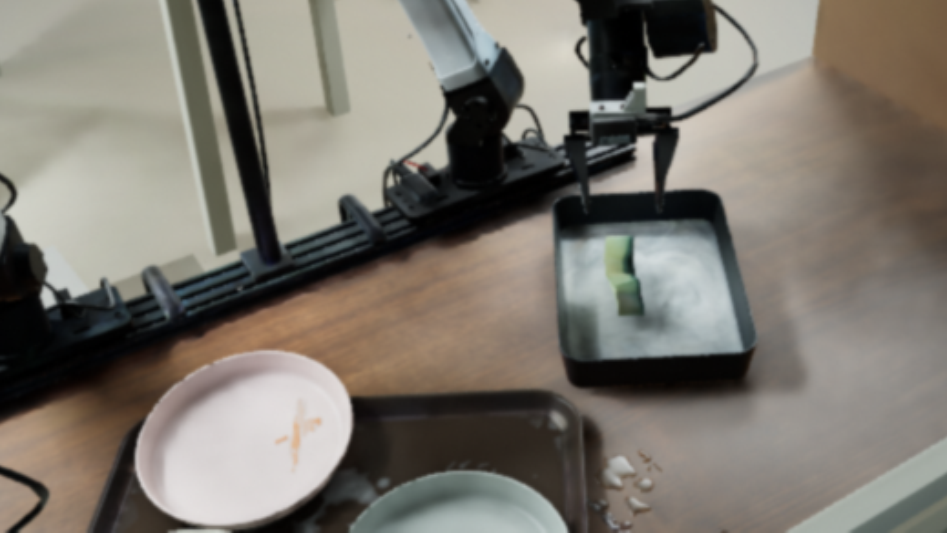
Let's figure out how wide the pale pink plate at <270, 440> is. (Unit: inches) Round it. Write numbers in words.

Seven inches

What depth does the camera see the pale pink plate at <270, 440> at (inches)? Round it. Write numbers in words.

Forty-one inches

